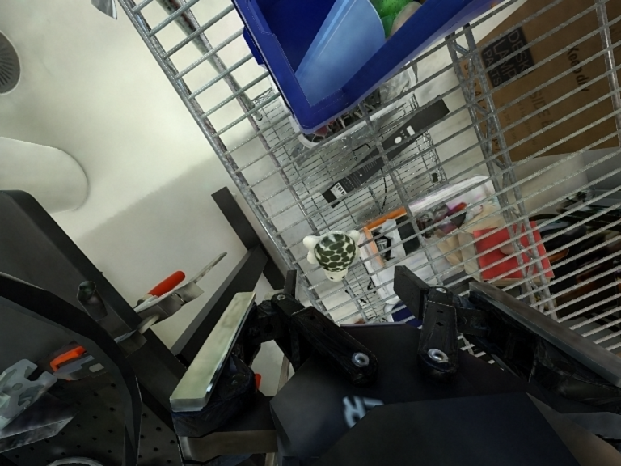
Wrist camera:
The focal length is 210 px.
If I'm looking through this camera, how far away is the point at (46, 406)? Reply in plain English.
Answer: The distance from the camera to the point at (46, 406) is 22.2 cm.
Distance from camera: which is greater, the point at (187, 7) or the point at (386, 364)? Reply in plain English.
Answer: Of the two, the point at (187, 7) and the point at (386, 364), the farther is the point at (187, 7).
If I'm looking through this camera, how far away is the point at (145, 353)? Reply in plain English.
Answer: The camera is separated from the point at (145, 353) by 23.4 cm.
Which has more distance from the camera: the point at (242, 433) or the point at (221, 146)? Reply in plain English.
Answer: Out of the point at (221, 146) and the point at (242, 433), the one further from the camera is the point at (221, 146).
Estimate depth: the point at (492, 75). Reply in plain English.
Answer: Relative to the camera, the point at (492, 75) sits at a depth of 71.5 cm.
